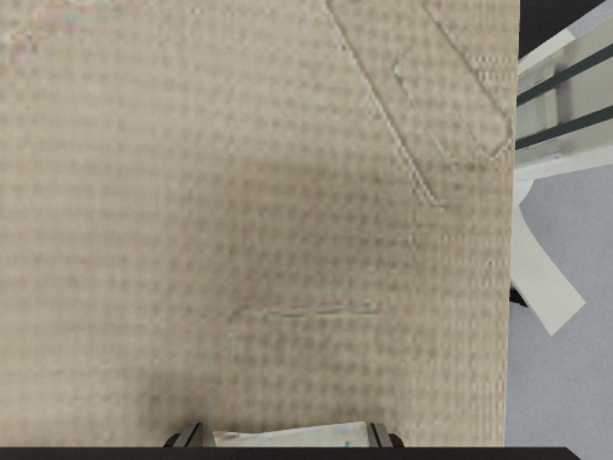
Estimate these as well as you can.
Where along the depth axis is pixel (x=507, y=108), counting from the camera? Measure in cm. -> 20.5 cm
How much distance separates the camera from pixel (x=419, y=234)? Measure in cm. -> 19.9 cm
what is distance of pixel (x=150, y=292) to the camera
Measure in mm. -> 182 mm
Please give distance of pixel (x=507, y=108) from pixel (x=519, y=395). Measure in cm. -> 99.0 cm
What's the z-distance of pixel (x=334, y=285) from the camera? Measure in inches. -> 7.6 in
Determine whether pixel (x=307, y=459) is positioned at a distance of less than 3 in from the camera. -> yes
